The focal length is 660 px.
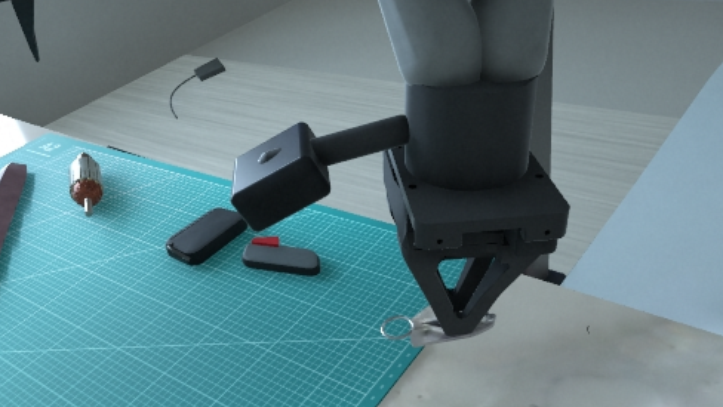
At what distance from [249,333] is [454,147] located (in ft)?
0.787

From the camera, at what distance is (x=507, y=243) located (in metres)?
0.307

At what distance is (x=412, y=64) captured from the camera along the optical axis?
0.905 ft

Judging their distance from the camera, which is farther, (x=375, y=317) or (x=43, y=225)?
(x=43, y=225)

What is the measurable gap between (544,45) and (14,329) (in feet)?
1.438

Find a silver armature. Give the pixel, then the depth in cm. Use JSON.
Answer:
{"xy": [85, 193], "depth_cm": 62.3}

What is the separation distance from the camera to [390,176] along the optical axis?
1.116 ft

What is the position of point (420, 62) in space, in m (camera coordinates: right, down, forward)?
(0.024, -0.057, 0.273)

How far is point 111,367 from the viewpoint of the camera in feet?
1.468

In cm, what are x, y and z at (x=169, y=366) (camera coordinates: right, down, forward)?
(-13.0, 11.0, 44.1)

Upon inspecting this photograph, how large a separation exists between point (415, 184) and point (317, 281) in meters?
0.216

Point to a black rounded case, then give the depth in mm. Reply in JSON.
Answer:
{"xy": [209, 239], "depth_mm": 539}

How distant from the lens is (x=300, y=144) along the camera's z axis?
0.970 feet

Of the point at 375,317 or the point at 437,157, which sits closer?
the point at 437,157

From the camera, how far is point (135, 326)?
48.1cm

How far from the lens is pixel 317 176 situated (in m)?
0.288

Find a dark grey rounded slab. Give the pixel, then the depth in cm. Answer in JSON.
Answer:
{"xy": [279, 258], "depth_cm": 51.1}

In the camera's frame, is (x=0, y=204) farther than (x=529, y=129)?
Yes

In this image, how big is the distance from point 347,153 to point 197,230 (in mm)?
289

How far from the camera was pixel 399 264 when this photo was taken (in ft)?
1.643
